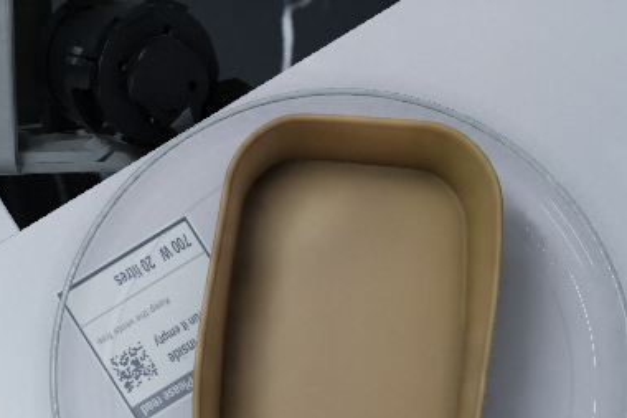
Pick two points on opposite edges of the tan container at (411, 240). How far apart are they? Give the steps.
Actual size ≈ 11.8 cm
Opposite edges: (203, 301), (493, 333)
Size in the image = √((493 − 203)² + (333 − 301)²) = 292 px
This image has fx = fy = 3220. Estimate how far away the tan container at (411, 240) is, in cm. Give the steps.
Distance from the camera = focal length × actual size / size in the image = 3220 × 11.8 / 292 = 130.1 cm
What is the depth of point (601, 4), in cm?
139.1
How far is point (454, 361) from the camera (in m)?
1.34
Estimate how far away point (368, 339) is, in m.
1.34
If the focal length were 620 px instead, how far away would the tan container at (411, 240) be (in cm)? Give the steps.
Distance from the camera = focal length × actual size / size in the image = 620 × 11.8 / 292 = 25.1 cm
